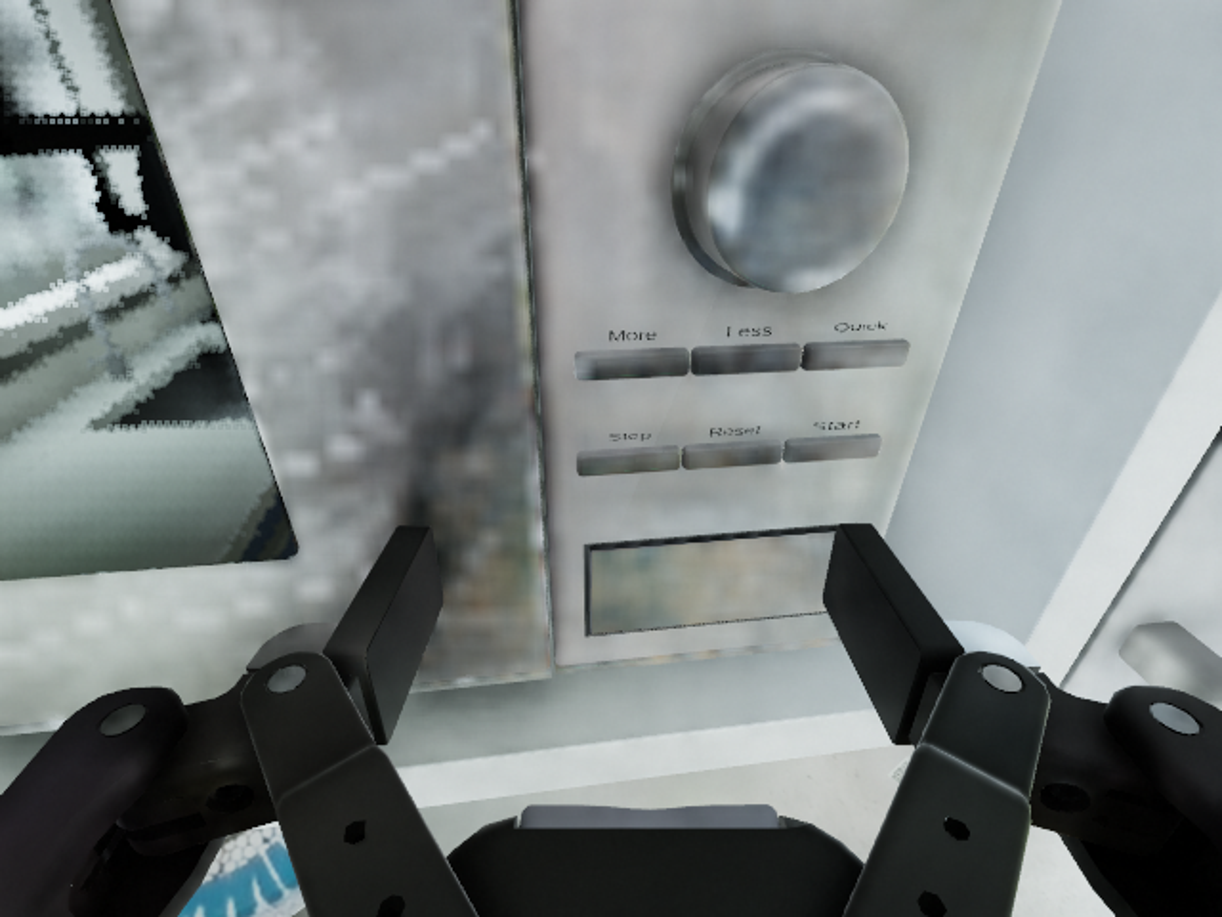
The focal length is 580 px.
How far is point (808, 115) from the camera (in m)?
0.081
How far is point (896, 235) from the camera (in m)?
0.105
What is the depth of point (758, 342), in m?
0.113
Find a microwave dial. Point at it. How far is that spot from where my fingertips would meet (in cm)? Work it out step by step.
Where the fingertips would meet: pixel (631, 528), depth ≈ 13.8 cm
Microwave dial: pixel (823, 138), depth ≈ 8.2 cm
Ahead = object depth - fingertip depth = 8.2 - 13.8 = -5.6 cm
Right of the fingertips ≈ 2.5 cm
Down from the fingertips ≈ -6.2 cm
Straight-line distance = √(ahead² + right² + down²) = √((-5.6)² + 2.5² + (-6.2)²) = 8.7 cm
